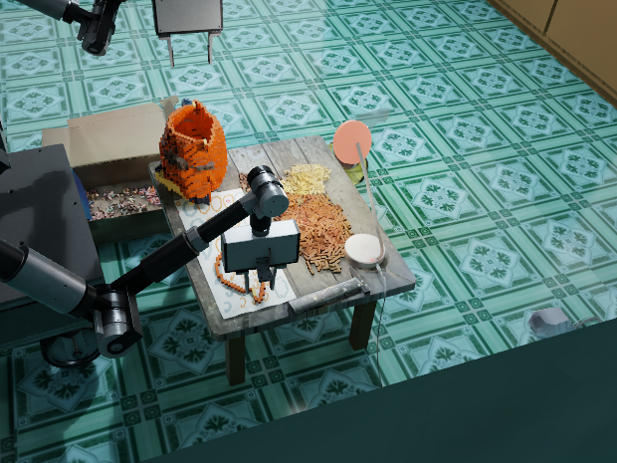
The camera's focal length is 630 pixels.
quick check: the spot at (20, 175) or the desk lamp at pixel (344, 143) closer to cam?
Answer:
The desk lamp at pixel (344, 143)
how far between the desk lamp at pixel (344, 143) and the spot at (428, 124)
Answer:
1.27 m
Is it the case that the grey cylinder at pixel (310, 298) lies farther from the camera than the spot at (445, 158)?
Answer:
No
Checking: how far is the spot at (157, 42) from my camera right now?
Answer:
2.82 m
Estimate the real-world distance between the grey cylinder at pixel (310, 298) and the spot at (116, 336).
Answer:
0.45 m
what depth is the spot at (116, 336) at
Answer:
1.06 m
